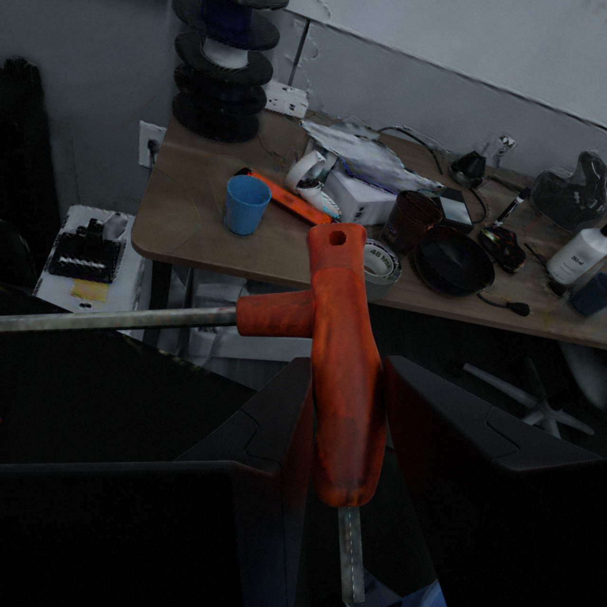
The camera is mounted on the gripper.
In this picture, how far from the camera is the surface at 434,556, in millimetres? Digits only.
78
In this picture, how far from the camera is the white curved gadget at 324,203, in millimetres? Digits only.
857
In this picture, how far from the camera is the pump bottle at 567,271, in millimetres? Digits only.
993
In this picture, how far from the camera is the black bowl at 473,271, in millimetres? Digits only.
901
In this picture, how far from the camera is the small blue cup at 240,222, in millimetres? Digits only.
744
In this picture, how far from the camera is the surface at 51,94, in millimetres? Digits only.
1141
